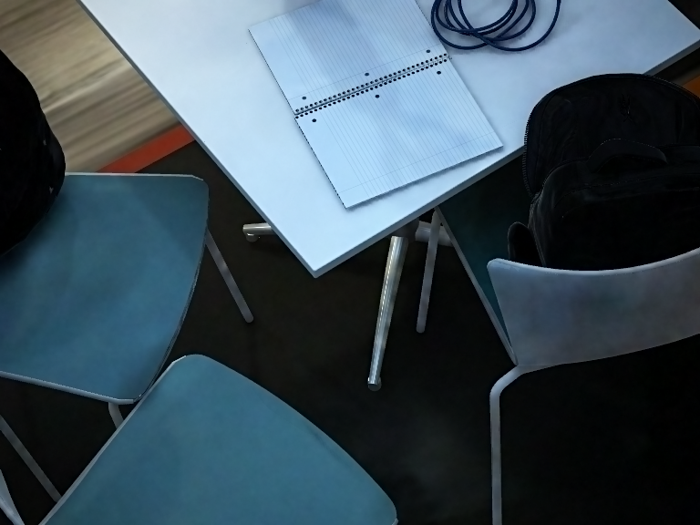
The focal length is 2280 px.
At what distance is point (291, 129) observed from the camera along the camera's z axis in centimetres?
358.5

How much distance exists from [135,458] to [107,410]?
60.2 cm

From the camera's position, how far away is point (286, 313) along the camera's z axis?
167.45 inches

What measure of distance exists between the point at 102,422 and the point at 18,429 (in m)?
0.153

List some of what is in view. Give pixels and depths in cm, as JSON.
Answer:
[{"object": "white notebook", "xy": [408, 66], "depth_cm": 363.9}, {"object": "chair", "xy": [20, 447], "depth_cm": 387.6}, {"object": "blue coiled cable", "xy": [473, 31], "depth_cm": 364.4}]

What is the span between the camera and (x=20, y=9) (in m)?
4.741

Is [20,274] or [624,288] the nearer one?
[624,288]

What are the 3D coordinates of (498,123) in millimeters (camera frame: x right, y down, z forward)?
(232, -218, 3566)

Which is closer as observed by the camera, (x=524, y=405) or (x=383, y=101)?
(x=383, y=101)

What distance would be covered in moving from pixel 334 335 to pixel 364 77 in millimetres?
730

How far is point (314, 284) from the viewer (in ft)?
14.063

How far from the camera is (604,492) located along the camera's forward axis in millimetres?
3989

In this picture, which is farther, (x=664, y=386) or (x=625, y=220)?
(x=664, y=386)

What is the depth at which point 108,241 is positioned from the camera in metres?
3.812

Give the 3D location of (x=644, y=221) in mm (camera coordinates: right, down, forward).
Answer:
(427, -60, 3298)

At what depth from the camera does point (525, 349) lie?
3539mm

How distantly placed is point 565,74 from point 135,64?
694mm

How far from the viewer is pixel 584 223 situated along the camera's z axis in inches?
129.97
